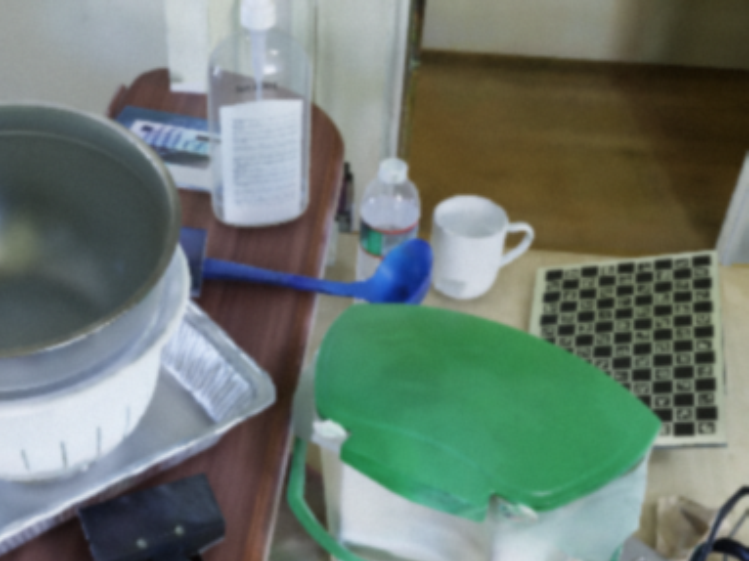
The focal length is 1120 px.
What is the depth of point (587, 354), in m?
1.193
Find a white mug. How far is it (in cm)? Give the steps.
Location: (476, 217)
Opposite edges: (434, 210), (498, 271)
Size in pixels = sqrt((498 - 434)**2 + (271 - 210)**2) = 88 px
Physical size ~ 10.2 cm
Distance = focal length * physical size / size in pixels = 1120 * 10.2 / 88 = 129.8 cm
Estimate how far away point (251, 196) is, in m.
1.112
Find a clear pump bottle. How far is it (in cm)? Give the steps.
Location: (274, 145)
Opposite edges: (209, 125), (310, 125)
Size in pixels = 310 - 209 = 101 px
Physical size ~ 9.8 cm
Distance = focal length * physical size / size in pixels = 1120 * 9.8 / 101 = 108.7 cm
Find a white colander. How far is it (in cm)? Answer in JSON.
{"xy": [47, 436], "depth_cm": 80.7}
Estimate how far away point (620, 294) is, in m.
1.247
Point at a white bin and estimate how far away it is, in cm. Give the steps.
Location: (450, 425)
Opposite edges: (297, 388), (621, 550)
Size in pixels = sqrt((621 - 297)**2 + (550 - 388)**2) = 362 px
Physical size ~ 28.4 cm
Distance = focal length * physical size / size in pixels = 1120 * 28.4 / 362 = 87.9 cm
